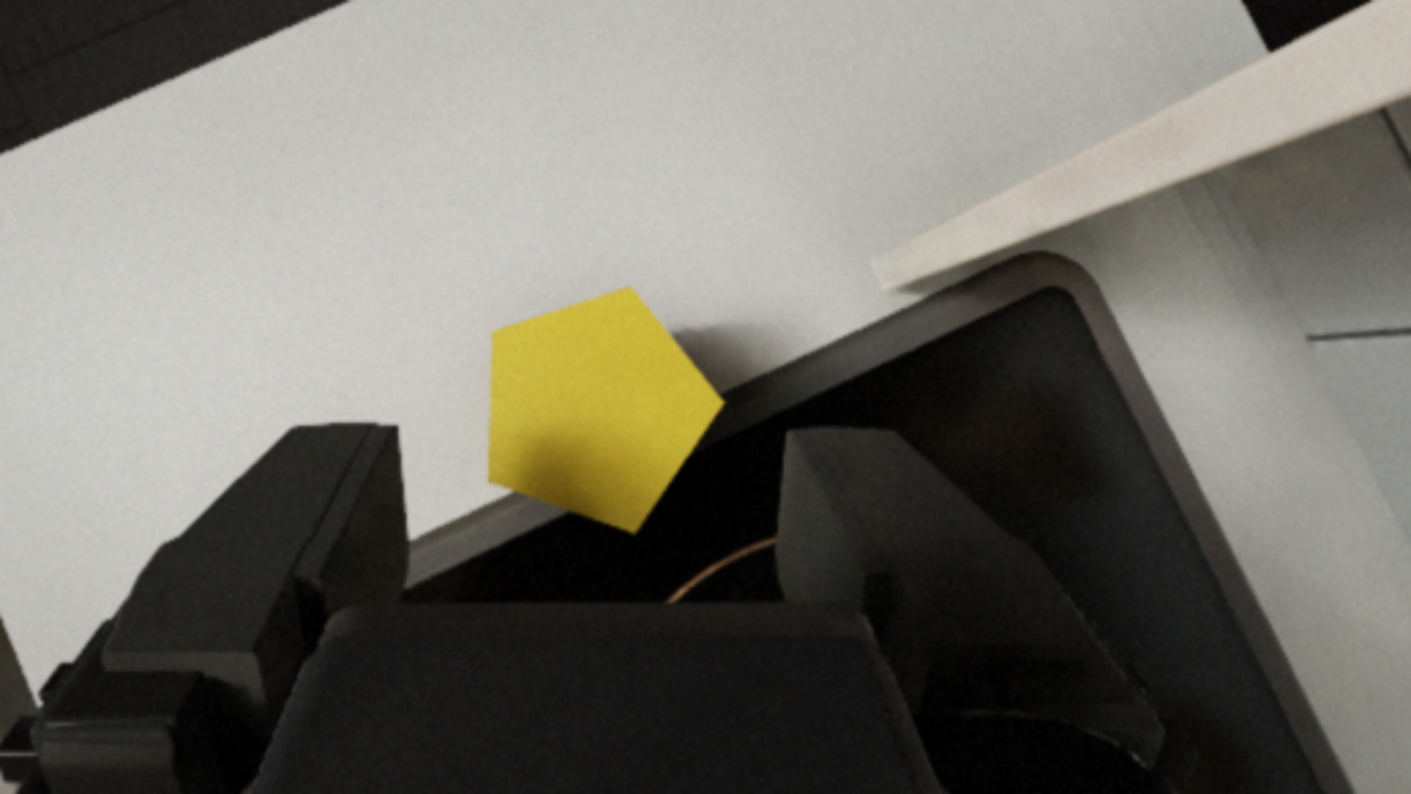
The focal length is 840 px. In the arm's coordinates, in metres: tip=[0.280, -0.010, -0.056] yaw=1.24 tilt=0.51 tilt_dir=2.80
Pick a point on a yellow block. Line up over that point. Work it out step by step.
Yellow block: at (593, 375)
Where the gripper would land: (594, 473)
Offset right in the picture ≈ 0.000 m
Offset up in the picture ≈ 0.016 m
Picture right, in the arm's axes = (cos(yaw), sin(yaw)) = (cos(1.24), sin(1.24)) = (0.325, 0.946)
Picture up, in the arm's axes = (-sin(yaw), cos(yaw)) = (-0.946, 0.325)
Move = offset right * picture right + offset up * picture up = 0.000 * (0.325, 0.946) + 0.016 * (-0.946, 0.325) = (-0.015, 0.005) m
Goal = tip + move = (0.280, -0.010) + (-0.015, 0.005) = (0.265, -0.005) m
Distance to move = sqrt((-0.015)^2 + 0.005^2) = 0.016 m
Lined up already (within 0.02 m)? 0.016 < 0.02, so yes
